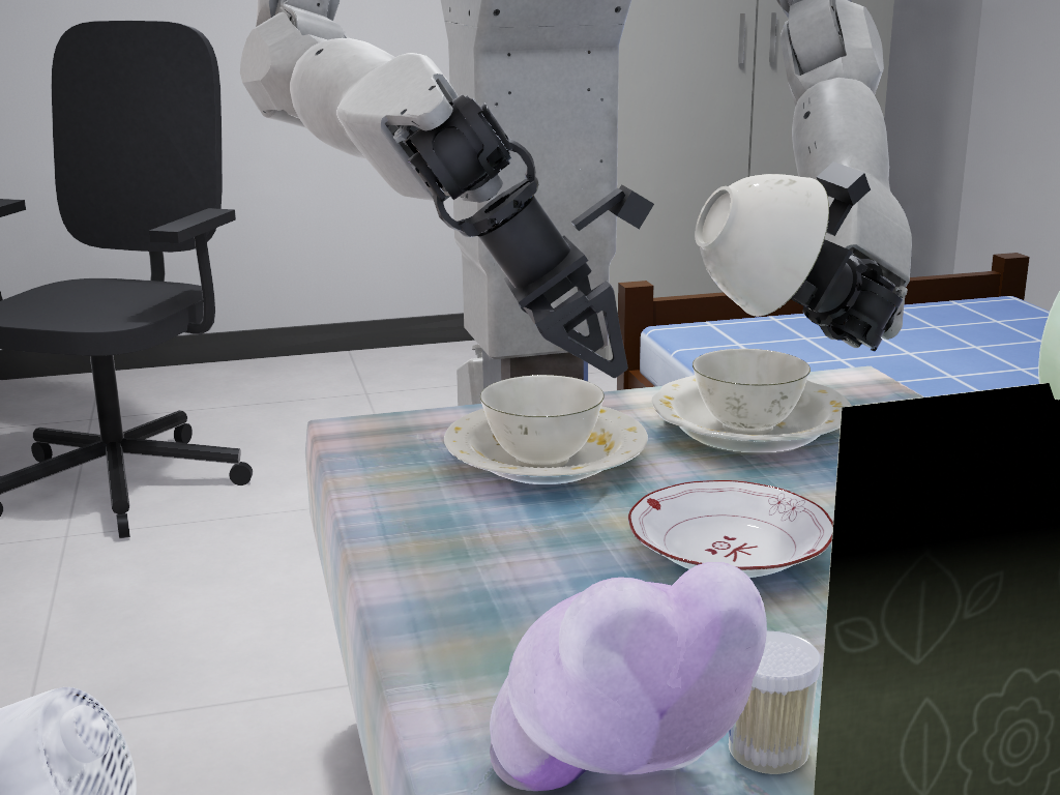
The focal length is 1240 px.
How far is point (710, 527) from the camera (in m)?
1.165
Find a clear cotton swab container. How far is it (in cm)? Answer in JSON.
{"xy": [783, 723], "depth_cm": 80.7}
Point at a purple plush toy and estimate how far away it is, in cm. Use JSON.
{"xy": [629, 696], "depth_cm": 67.9}
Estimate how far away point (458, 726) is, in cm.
87.9
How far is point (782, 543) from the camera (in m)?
1.129
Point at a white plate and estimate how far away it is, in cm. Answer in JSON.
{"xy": [760, 547], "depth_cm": 112.6}
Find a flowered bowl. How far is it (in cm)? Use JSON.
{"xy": [743, 217], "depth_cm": 104.5}
